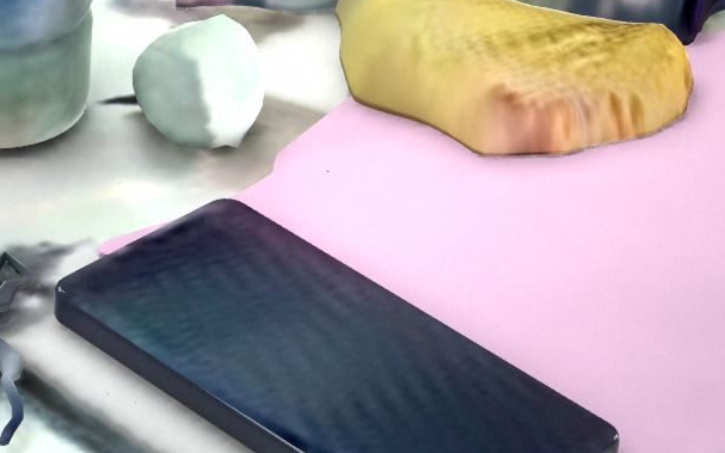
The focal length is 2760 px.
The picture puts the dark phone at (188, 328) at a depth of 85.4 cm.
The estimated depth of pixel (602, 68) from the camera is 98.4 cm.
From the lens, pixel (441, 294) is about 89.8 cm away.
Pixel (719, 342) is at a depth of 89.0 cm.
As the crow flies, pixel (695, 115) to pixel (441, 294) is 15.6 cm.
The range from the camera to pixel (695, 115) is 100.5 cm.
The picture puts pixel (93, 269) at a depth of 87.5 cm.
